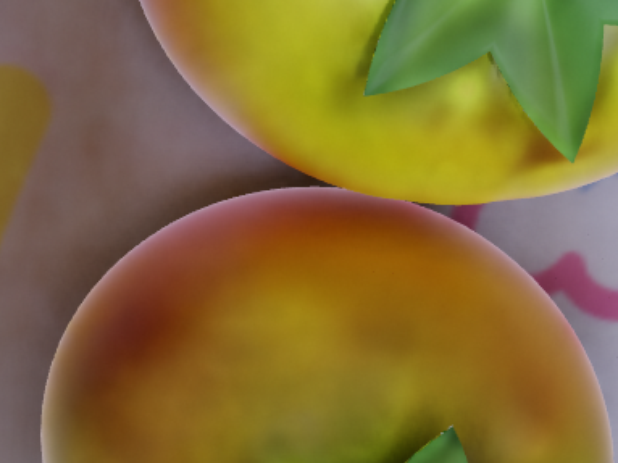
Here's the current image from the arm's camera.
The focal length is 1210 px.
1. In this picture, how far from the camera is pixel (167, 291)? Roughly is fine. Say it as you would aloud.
fourteen centimetres
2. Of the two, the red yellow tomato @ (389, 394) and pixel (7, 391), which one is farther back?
pixel (7, 391)
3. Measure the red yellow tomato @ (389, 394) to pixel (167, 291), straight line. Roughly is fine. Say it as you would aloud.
three centimetres
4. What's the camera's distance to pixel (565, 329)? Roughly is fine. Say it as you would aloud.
fifteen centimetres
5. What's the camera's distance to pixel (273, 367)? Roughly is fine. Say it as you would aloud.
thirteen centimetres
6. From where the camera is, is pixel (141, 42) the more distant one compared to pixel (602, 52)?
yep
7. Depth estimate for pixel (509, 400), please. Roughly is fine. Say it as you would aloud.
fourteen centimetres
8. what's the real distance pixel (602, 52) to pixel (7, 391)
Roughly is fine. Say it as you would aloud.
eleven centimetres
